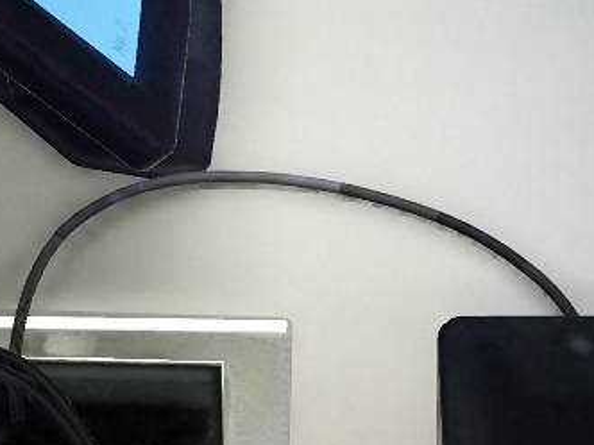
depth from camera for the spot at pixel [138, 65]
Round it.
79 centimeters
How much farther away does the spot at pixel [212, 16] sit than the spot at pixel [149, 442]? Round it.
13 centimeters
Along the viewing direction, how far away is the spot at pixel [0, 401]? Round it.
78 centimeters
